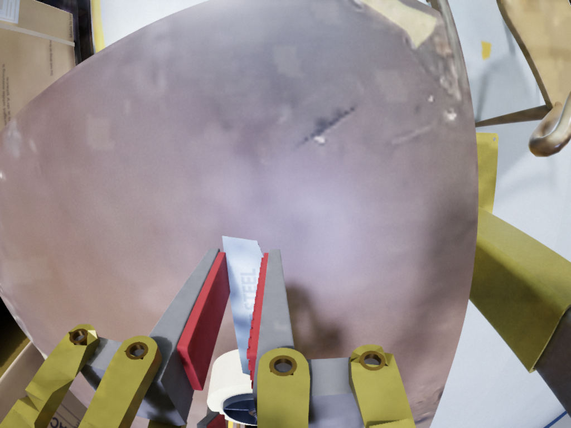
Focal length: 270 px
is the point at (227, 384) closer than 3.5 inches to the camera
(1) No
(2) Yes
1
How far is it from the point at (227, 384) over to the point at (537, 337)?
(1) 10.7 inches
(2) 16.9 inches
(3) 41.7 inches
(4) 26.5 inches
2
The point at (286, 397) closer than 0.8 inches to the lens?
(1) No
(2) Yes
1
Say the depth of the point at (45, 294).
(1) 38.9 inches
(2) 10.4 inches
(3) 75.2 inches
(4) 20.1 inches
2
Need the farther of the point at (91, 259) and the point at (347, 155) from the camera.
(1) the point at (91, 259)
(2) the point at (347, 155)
1
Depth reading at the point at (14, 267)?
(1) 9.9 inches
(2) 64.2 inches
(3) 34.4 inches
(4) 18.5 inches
1
